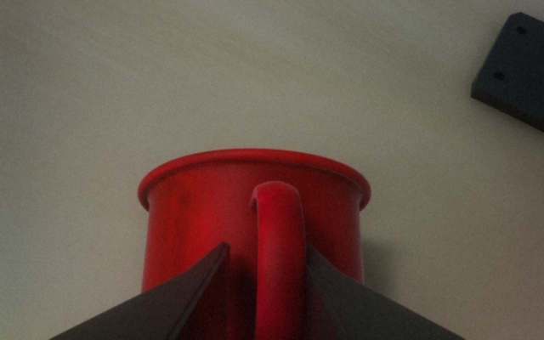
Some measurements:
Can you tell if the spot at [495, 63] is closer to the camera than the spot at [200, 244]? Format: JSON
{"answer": false}
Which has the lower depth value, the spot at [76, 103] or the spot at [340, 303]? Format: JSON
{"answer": "spot at [340, 303]"}
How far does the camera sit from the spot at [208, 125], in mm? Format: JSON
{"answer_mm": 251}
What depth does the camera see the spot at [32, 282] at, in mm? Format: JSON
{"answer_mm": 209}
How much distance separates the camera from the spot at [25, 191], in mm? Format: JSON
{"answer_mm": 228}
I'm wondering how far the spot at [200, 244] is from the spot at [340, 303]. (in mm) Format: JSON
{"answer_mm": 66}
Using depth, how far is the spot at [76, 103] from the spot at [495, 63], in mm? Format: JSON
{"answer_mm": 231}
